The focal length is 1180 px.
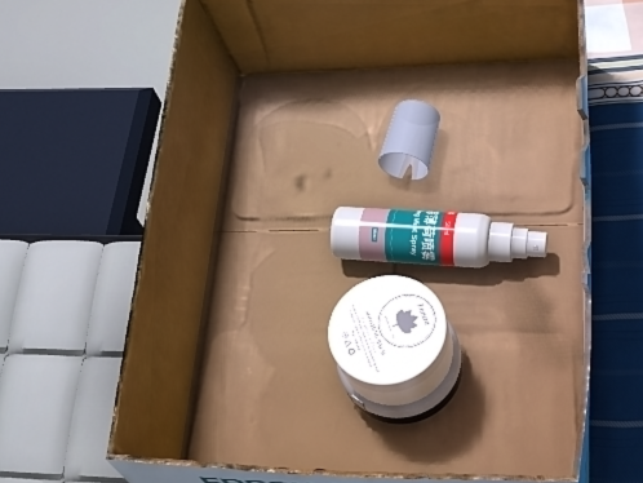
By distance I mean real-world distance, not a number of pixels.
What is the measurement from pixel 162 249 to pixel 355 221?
0.126m

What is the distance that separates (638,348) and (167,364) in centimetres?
28.7

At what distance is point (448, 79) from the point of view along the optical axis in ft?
2.725

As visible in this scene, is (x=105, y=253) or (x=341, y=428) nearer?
(x=341, y=428)

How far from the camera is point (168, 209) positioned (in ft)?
2.386

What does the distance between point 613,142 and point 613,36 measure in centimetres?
8.6

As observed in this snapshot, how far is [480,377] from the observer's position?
28.42 inches

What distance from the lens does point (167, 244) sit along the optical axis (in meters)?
0.723

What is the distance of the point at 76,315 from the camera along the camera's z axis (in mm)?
1068

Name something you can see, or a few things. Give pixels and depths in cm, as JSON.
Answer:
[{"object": "hollow cylinder", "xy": [409, 142], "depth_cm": 77.4}, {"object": "spray bottle", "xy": [470, 229], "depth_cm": 73.3}]

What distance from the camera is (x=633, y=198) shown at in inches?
30.18

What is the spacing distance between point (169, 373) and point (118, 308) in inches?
13.95

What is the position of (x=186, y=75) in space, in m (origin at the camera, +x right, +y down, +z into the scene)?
(-0.088, -0.108, 0.768)

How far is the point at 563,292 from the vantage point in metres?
0.737

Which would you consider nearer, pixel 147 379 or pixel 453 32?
pixel 147 379

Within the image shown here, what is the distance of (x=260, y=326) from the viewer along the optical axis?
0.771m

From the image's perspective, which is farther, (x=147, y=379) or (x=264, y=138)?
(x=264, y=138)

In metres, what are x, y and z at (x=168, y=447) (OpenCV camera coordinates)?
(-0.094, 0.127, 0.718)
